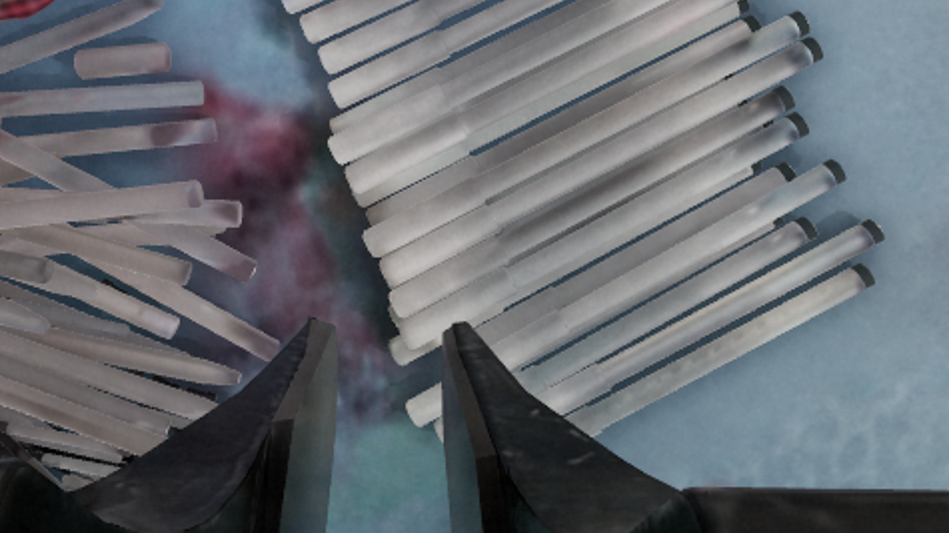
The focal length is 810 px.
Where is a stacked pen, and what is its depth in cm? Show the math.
Location: (436, 322)
Edge pixels: (403, 337), (805, 121)
Size in the image = sqrt((805 - 403)**2 + (337 - 121)**2) = 456 px
Real size ~ 14.7 cm
Depth = focal length * real size / size in the image = 810 * 14.7 / 456 = 26.1 cm
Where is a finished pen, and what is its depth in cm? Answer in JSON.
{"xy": [828, 290], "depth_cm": 27.1}
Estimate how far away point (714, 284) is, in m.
0.273
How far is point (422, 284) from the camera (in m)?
0.272
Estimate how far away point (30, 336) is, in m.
0.285
